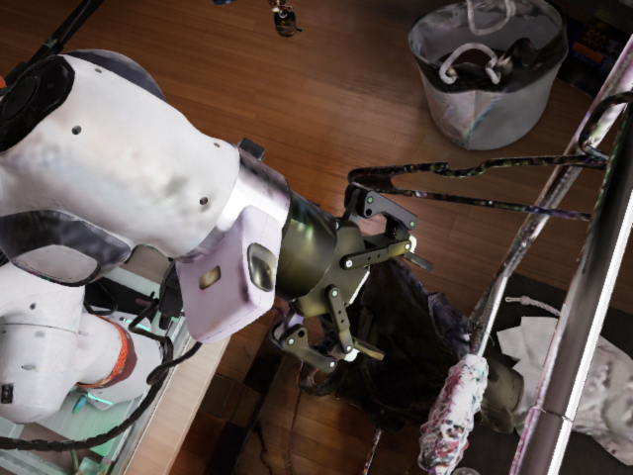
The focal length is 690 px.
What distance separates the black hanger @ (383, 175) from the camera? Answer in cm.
Approx. 64 cm.
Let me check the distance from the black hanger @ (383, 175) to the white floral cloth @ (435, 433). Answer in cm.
Approx. 65 cm.
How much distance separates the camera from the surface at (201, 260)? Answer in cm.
Approx. 46 cm.
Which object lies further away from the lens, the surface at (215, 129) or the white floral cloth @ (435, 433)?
The surface at (215, 129).
